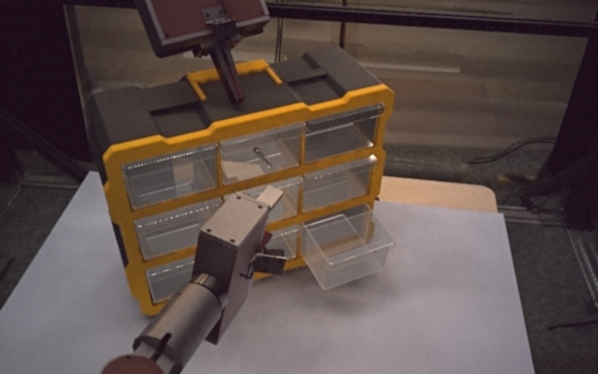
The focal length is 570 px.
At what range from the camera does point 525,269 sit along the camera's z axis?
5.655 feet

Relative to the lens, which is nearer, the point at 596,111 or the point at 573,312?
the point at 573,312

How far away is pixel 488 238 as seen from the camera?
100.6 centimetres

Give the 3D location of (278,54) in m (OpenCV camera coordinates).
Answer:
(-0.079, -0.510, 2.170)

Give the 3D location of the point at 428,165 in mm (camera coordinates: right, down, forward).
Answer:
(484, -80, 2109)

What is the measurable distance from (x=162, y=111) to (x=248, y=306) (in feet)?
1.088

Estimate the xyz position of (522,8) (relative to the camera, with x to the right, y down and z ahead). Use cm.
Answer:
(79.5, -63.6, 201.3)

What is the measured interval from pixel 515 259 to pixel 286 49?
3.651ft

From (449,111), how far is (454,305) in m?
1.643

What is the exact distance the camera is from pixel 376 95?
2.561ft

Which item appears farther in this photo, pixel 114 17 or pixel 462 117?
pixel 462 117

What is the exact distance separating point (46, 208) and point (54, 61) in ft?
1.590

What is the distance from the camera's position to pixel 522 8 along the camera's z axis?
2.015 metres

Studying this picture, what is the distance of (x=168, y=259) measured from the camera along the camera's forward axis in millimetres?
799

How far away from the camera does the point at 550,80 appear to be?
7.186 feet

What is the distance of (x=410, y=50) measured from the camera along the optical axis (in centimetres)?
213.5

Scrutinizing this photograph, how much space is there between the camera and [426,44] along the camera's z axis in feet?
6.950

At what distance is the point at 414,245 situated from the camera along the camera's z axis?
0.989 metres

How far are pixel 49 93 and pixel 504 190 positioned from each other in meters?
1.616

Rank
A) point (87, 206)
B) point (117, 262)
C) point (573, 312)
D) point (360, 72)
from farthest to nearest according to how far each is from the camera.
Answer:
point (573, 312), point (87, 206), point (117, 262), point (360, 72)

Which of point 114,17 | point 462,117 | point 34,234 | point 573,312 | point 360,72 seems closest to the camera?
point 360,72

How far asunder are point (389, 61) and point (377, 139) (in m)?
1.414

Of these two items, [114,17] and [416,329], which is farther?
[114,17]
